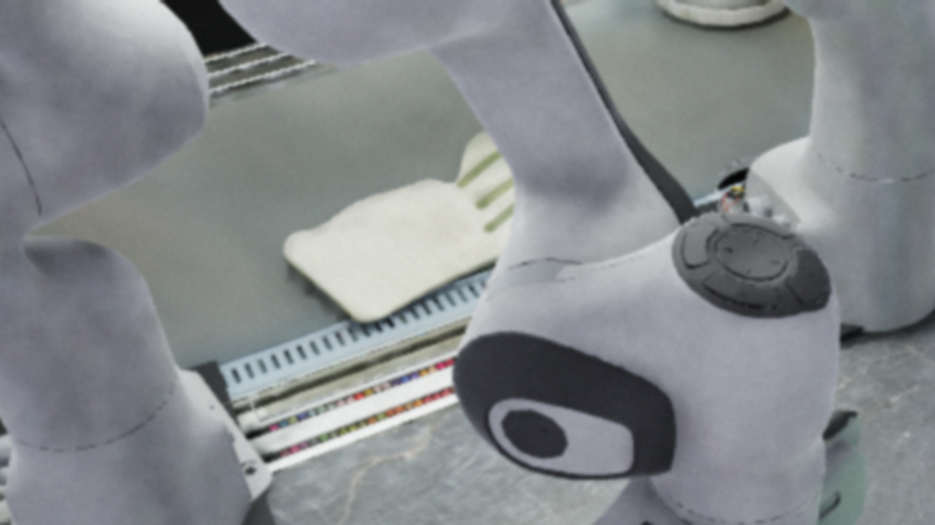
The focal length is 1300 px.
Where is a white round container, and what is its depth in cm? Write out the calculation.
Location: (729, 13)
Opposite edges: (672, 11), (775, 11)
Size in pixels = 775 − 672 = 103 px
Actual size ≈ 11.2 cm
Distance = focal length × actual size ÷ size in pixels = 1300 × 11.2 ÷ 103 = 141.4 cm
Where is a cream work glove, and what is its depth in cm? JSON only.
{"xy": [451, 224], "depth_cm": 116.2}
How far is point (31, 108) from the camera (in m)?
0.67
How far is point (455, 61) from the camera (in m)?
0.60
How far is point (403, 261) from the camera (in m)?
1.13
